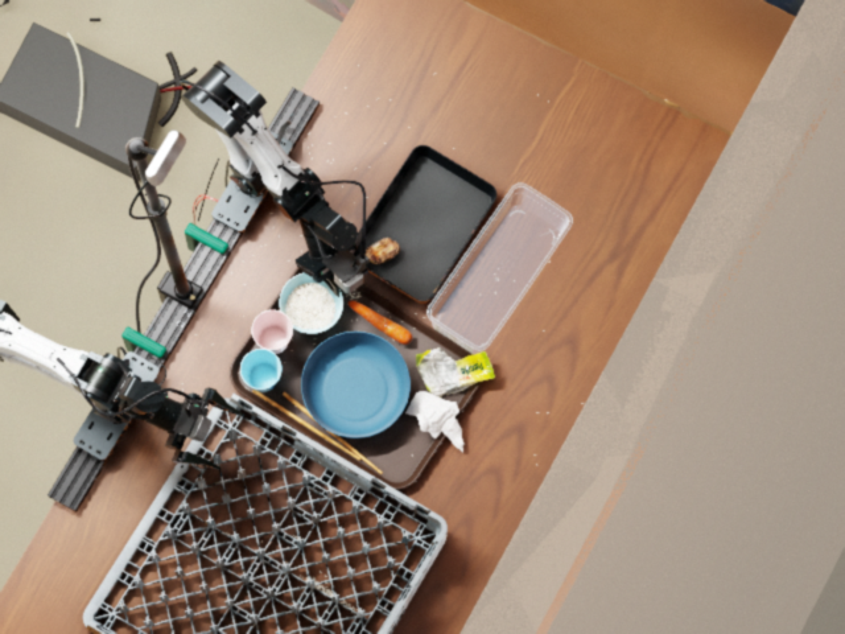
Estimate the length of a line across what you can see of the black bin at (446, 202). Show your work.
Physical size ~ 26.3 cm
Edges: (385, 281), (460, 165)
Size in pixels = sqrt((460 - 385)**2 + (281 - 165)**2) = 138 px
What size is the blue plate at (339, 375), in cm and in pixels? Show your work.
Physical size ~ 19.8 cm
Edges: (317, 422), (393, 346)
Size in pixels = sqrt((393 - 317)**2 + (422 - 346)**2) = 107 px
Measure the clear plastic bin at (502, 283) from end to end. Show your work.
Physical size ~ 33.0 cm
Edges: (449, 339), (547, 198)
Size in pixels = sqrt((547 - 449)**2 + (339 - 198)**2) = 172 px
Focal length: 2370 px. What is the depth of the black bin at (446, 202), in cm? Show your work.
Distance from the camera = focal length * physical size / size in pixels = 2370 * 26.3 / 138 = 451.7 cm
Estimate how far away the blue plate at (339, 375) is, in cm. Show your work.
Distance from the camera = focal length * physical size / size in pixels = 2370 * 19.8 / 107 = 438.6 cm
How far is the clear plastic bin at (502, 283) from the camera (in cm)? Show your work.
Distance from the camera = focal length * physical size / size in pixels = 2370 * 33.0 / 172 = 454.7 cm
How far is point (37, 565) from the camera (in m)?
4.32
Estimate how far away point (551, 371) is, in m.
4.44
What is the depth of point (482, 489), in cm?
438.6
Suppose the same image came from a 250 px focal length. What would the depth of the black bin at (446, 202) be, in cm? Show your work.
Distance from the camera = focal length * physical size / size in pixels = 250 * 26.3 / 138 = 47.6 cm
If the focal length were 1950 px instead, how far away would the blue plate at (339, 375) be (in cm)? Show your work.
Distance from the camera = focal length * physical size / size in pixels = 1950 * 19.8 / 107 = 360.8 cm
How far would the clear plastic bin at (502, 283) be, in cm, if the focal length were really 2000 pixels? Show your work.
Distance from the camera = focal length * physical size / size in pixels = 2000 * 33.0 / 172 = 383.7 cm
